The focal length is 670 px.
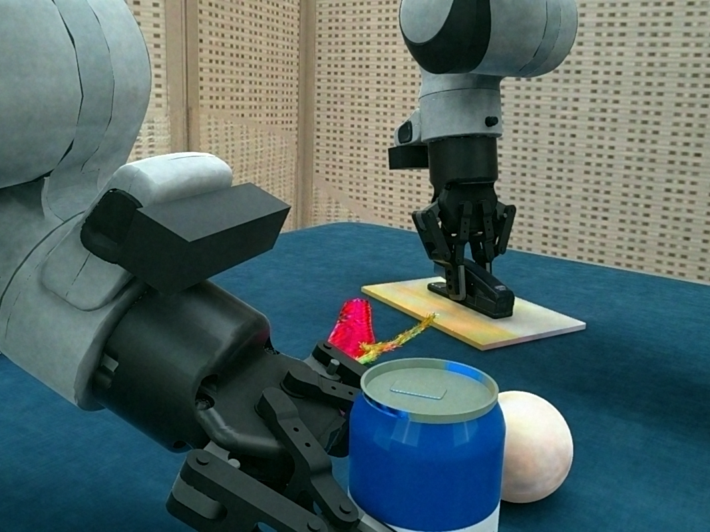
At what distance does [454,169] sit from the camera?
69.8cm

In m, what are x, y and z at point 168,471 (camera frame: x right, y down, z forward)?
(-0.112, 0.124, 0.406)

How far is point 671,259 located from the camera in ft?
4.075

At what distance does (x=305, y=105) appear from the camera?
1660 millimetres

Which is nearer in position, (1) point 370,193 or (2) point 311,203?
(1) point 370,193

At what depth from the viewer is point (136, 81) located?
0.303 metres

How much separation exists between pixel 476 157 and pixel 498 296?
0.481 feet

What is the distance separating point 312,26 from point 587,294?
1.060 m

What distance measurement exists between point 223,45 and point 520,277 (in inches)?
30.60

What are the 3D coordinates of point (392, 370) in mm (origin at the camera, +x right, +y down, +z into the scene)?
(17, 47, 303)

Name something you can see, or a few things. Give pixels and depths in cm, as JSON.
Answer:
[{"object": "colourful feather shuttlecock", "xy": [350, 325], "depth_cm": 55.4}]

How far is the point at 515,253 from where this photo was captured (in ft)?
3.415

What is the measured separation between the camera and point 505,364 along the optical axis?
23.49 inches

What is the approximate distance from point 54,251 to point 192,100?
3.330ft

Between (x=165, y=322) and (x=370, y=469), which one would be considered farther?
(x=165, y=322)

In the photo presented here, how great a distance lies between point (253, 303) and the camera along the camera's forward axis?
2.402 ft

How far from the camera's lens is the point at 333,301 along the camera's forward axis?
2.471ft

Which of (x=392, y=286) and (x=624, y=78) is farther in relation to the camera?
(x=624, y=78)
